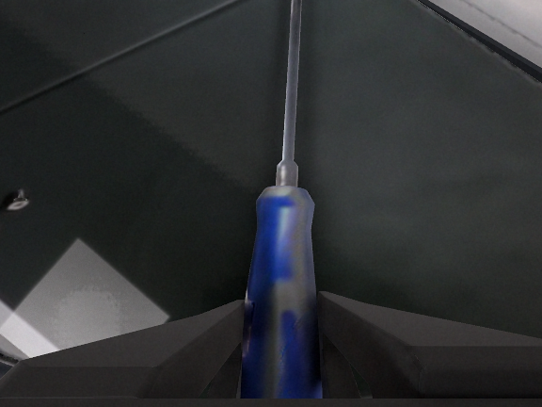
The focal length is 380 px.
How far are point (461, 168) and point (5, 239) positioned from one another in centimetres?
16.5

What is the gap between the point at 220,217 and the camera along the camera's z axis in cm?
13.7

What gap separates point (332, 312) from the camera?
0.087 m

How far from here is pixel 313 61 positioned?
0.471ft

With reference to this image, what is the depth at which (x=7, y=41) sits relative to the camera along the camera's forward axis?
0.487 ft

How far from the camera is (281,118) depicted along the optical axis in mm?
141

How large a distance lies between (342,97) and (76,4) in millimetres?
109

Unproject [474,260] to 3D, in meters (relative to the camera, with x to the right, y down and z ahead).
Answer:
(0.072, 0.020, 0.132)

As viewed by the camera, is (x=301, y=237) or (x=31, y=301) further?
(x=31, y=301)

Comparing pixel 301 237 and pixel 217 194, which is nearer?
pixel 301 237

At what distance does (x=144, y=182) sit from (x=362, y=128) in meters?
0.082

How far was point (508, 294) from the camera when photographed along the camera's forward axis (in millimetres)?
130

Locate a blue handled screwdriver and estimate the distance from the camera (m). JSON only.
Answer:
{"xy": [274, 315], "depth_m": 0.104}

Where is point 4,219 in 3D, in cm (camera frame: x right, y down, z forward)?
(-9.5, 0.6, 13.9)

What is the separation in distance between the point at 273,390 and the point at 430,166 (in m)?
0.092

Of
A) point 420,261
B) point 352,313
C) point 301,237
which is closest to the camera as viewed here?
point 352,313

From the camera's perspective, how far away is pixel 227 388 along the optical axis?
98 mm

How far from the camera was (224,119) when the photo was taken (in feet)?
0.465
